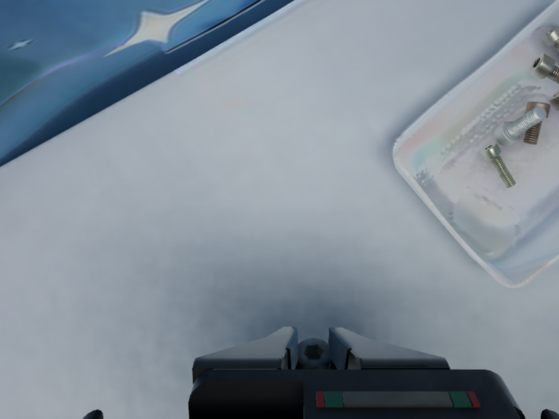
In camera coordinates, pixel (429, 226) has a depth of 364 mm.
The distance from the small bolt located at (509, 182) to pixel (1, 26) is 271 mm.
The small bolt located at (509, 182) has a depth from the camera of 353 mm.
